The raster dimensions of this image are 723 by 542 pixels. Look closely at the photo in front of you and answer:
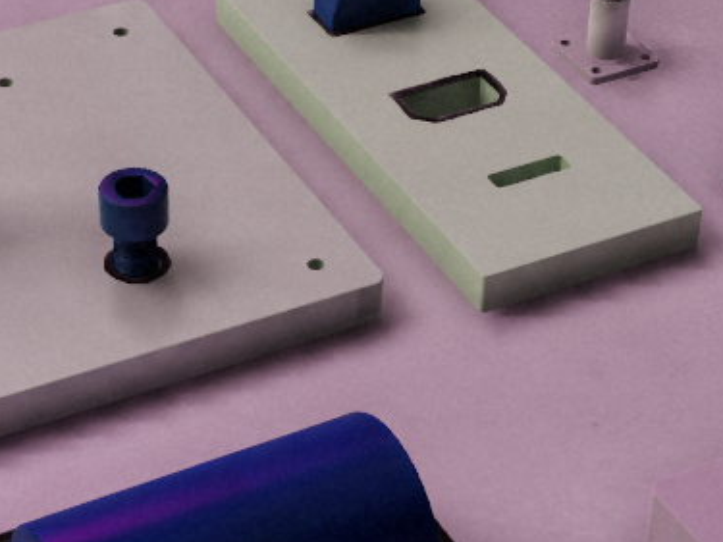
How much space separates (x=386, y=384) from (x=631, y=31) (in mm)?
134

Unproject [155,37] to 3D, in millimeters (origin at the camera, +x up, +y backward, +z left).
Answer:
(49, -499, 43)

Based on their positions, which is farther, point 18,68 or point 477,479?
point 18,68

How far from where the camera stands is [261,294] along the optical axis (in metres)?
0.43

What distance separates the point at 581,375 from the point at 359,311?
1.66 inches

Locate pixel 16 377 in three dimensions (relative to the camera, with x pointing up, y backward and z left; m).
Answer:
(-0.018, -0.409, 0.060)

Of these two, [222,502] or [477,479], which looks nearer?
[222,502]

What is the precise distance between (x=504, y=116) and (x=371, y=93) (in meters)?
0.03

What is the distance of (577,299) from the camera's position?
0.45 metres

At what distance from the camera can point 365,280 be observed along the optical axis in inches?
17.08

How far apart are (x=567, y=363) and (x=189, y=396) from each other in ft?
0.23

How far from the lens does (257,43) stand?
1.652ft

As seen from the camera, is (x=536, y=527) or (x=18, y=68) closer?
(x=536, y=527)

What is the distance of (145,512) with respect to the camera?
1.140 ft

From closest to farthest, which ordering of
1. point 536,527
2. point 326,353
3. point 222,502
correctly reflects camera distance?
point 222,502 → point 536,527 → point 326,353

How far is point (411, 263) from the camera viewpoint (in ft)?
1.49

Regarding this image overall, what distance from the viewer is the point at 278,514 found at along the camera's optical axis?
35.0 centimetres

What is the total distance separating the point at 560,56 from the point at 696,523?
0.528ft

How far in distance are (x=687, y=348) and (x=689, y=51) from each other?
0.10 metres

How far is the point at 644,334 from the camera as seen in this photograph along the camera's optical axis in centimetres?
43.7

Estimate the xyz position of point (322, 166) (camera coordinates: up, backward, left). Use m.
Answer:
(0.021, -0.478, 0.008)

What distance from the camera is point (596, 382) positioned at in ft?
1.40

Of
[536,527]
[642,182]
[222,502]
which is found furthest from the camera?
[642,182]
